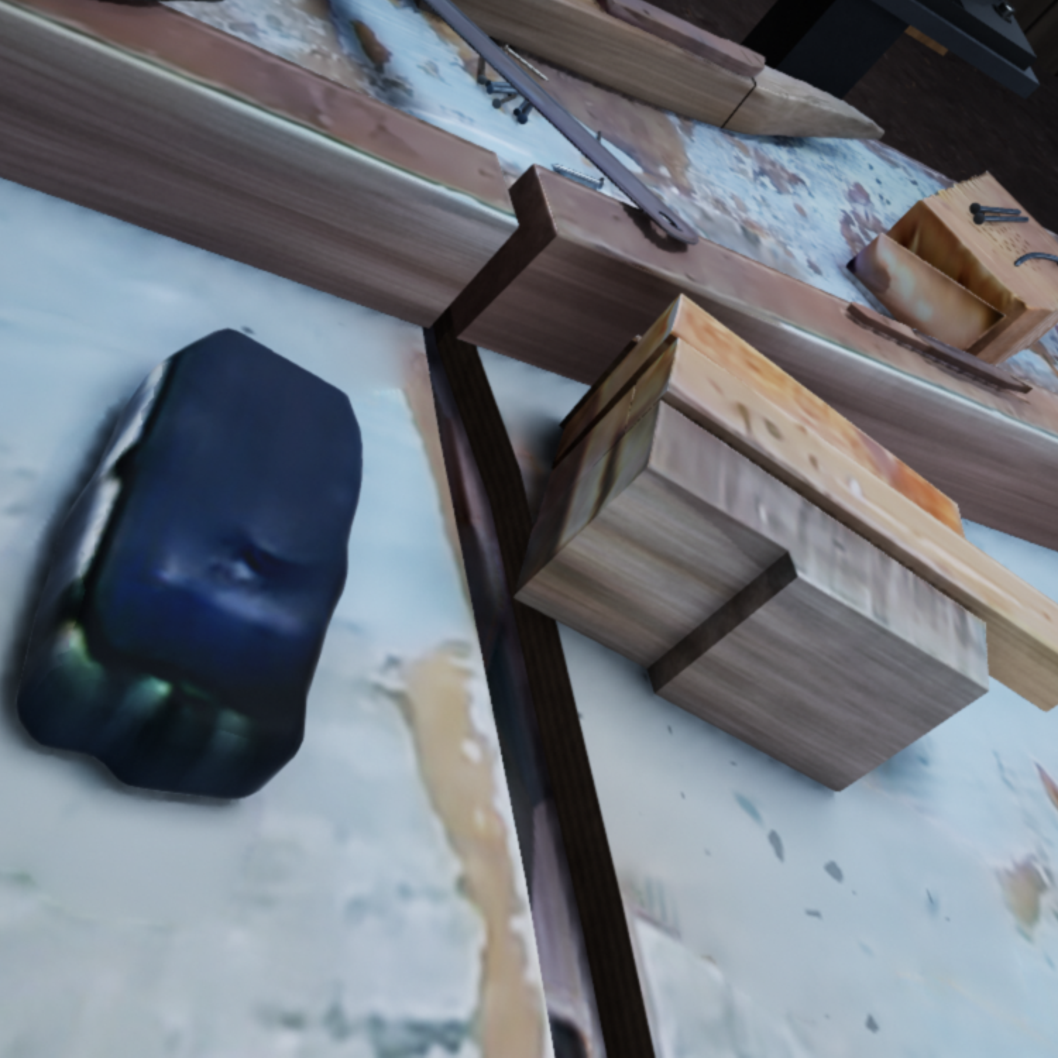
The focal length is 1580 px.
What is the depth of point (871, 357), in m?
0.504
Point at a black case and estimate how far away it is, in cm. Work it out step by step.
Location: (168, 611)
Endpoints: (62, 525), (339, 600)
Size in the image = √((339 − 62)² + (600 − 525)²) = 287 px
True size ≈ 5.9 cm
Distance from the camera = focal length × true size / size in the image = 1580 × 5.9 / 287 = 32.5 cm
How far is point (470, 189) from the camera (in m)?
0.426
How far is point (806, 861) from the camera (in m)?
0.409
